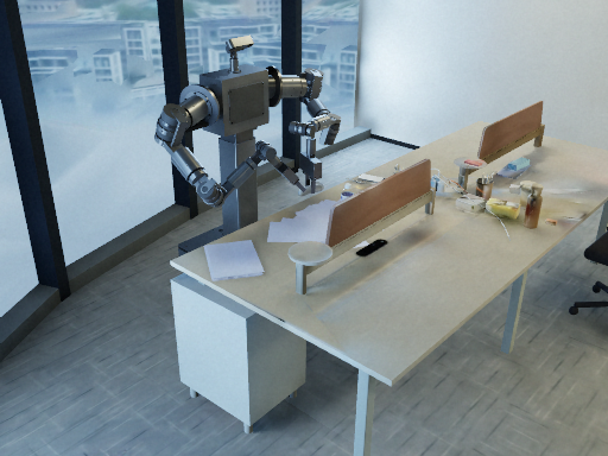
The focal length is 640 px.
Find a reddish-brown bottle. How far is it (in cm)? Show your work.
Position in the image: (531, 214)
Opposite edges: (529, 228), (537, 184)
Size in the image = sqrt((537 - 529)**2 + (228 - 184)**2) = 45 px
True size ~ 22.7 cm
Depth = focal length * true size / size in the image = 640 * 22.7 / 45 = 322.8 cm
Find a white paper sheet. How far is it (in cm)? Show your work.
Position in the image: (221, 258)
Opposite edges: (210, 261), (257, 255)
Size in the image = sqrt((257 - 210)**2 + (261 - 255)**2) = 47 px
True size ~ 20.9 cm
Depth = focal length * true size / size in the image = 640 * 20.9 / 47 = 284.6 cm
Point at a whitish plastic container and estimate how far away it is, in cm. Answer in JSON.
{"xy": [468, 206], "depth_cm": 329.9}
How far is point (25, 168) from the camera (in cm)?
353.4
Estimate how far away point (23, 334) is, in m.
3.559
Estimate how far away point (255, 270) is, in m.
2.744
